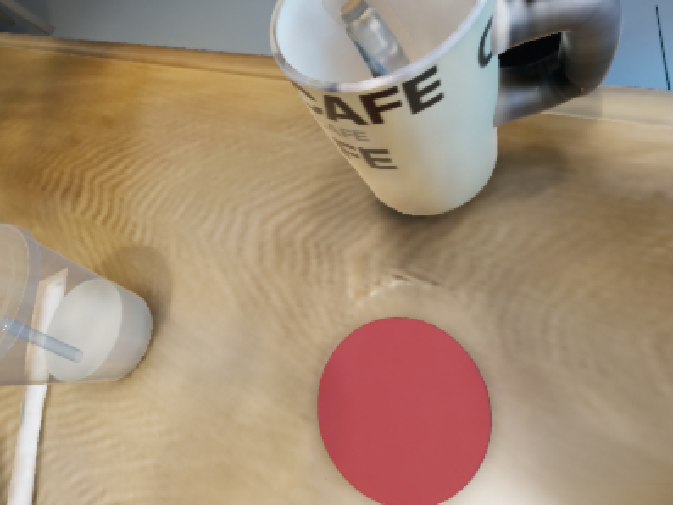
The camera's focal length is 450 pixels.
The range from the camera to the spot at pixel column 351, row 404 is 24.6 cm.
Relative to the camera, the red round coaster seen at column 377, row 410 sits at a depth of 24.0 cm.
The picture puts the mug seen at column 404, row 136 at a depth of 18.2 cm.
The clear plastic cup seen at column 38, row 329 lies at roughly 22.6 cm from the camera.
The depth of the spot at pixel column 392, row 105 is 16.3 cm.
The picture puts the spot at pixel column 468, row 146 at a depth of 20.6 cm.
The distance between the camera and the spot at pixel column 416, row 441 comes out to 22.9 cm.
